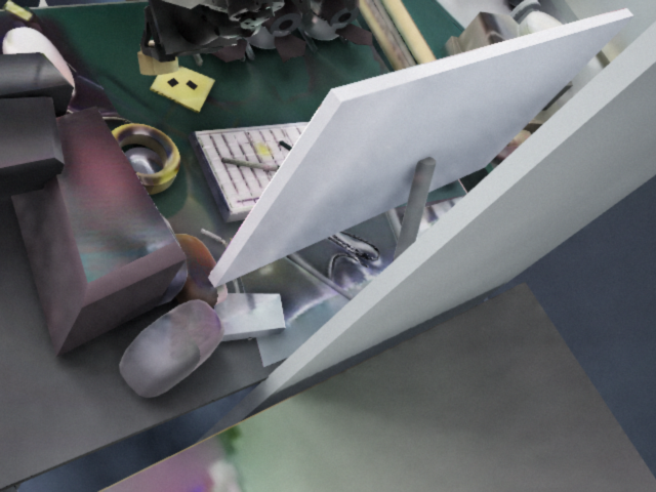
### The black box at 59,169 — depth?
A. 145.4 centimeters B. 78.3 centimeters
B.

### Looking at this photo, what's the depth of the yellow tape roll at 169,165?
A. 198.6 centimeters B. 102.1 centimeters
B.

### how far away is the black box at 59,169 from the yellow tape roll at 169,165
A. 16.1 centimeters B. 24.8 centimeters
B.

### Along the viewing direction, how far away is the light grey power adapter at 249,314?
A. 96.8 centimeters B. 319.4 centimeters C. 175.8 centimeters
A.

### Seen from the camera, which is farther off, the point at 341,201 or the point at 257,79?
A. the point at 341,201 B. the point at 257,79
B.

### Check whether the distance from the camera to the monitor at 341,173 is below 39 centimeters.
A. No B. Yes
A.

